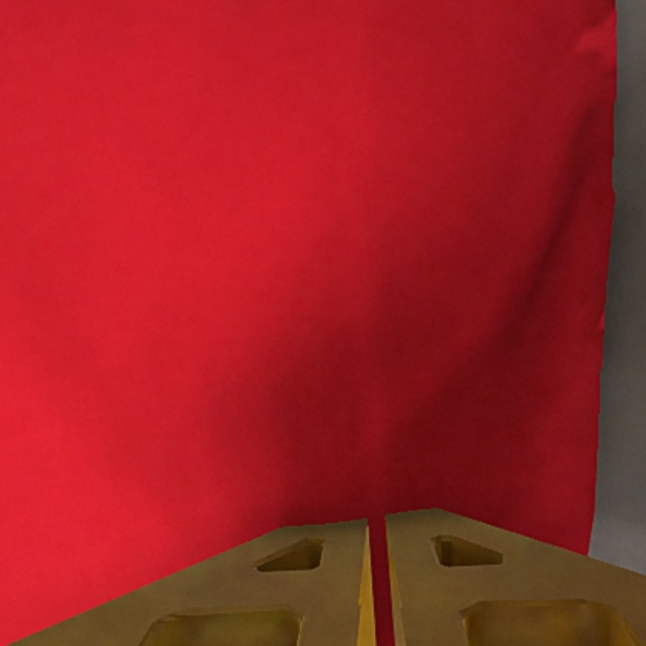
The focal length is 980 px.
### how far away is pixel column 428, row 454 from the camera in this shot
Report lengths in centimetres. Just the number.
8.8

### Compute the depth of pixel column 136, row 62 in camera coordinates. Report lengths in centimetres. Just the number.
6.8

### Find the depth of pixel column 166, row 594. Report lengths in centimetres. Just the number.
7.7

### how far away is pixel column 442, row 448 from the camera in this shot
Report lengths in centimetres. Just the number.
8.8

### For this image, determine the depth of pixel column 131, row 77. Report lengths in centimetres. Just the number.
6.9

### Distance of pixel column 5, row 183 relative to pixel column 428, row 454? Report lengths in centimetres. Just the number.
4.3

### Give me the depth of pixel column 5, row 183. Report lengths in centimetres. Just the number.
7.5

